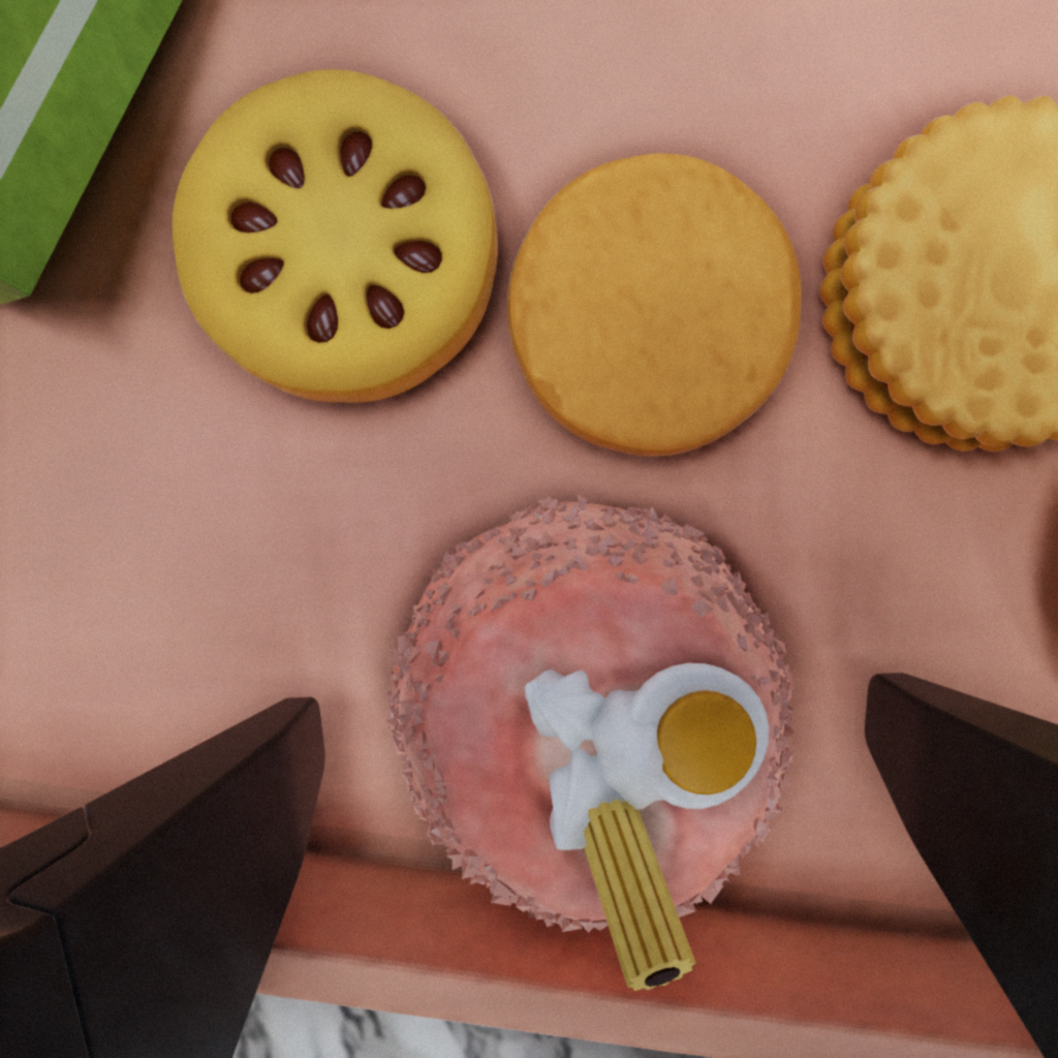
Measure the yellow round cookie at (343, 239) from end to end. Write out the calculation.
Real span ≈ 4.6 cm
Opposite edges: (188, 161), (485, 310)
Span in pixels = √((485 − 188)² + (310 − 161)²) = 332 px
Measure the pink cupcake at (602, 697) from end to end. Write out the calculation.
Real span ≈ 5.4 cm
Opposite edges: (492, 892), (698, 530)
Span in pixels = √((698 − 492)² + (892 − 530)²) = 417 px
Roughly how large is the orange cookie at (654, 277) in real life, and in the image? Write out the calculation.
Real span ≈ 4.3 cm
Opposite edges: (654, 154), (654, 456)
Span in pixels = 456 − 154 = 302 px
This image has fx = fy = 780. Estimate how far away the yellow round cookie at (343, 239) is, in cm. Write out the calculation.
Depth = focal length × real span / span in pixels = 780 × 4.6 / 332 = 10.8 cm
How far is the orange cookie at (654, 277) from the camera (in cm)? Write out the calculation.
Depth = focal length × real span / span in pixels = 780 × 4.3 / 302 = 11.1 cm
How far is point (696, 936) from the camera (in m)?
0.113
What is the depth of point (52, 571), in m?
0.120
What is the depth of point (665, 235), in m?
0.112
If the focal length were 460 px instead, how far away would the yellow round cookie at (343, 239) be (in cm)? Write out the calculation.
Depth = focal length × real span / span in pixels = 460 × 4.6 / 332 = 6.4 cm
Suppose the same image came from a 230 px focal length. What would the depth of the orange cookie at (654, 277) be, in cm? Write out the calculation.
Depth = focal length × real span / span in pixels = 230 × 4.3 / 302 = 3.3 cm
